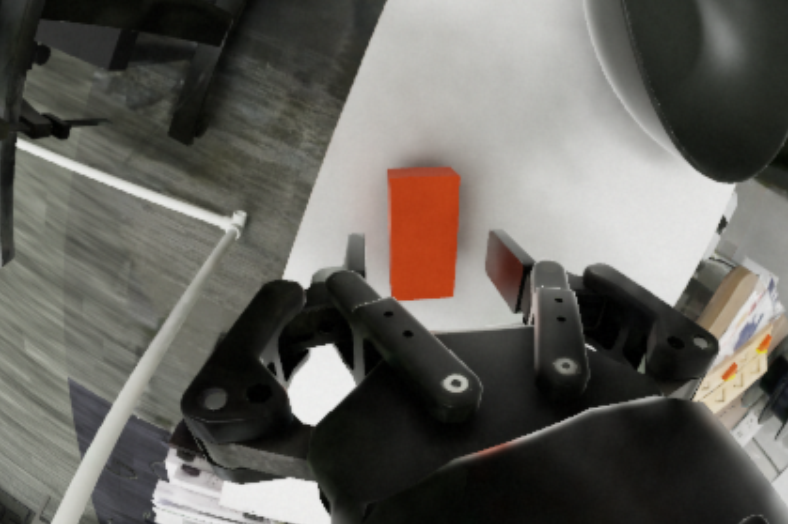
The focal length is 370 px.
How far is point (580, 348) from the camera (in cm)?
7.3
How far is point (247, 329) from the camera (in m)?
0.09
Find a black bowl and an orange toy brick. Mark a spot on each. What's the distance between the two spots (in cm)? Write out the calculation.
Black bowl: pixel (694, 76), depth ≈ 16.5 cm
Orange toy brick: pixel (427, 263), depth ≈ 18.0 cm
Gap in the image plane ≈ 21.4 cm
Depth gap = 18.0 − 16.5 = 1.5 cm
Total distance = √(gap in the image plane² + depth gap²) = √(21.4² + 1.5²) = 21.5 cm
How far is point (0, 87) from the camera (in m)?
0.20
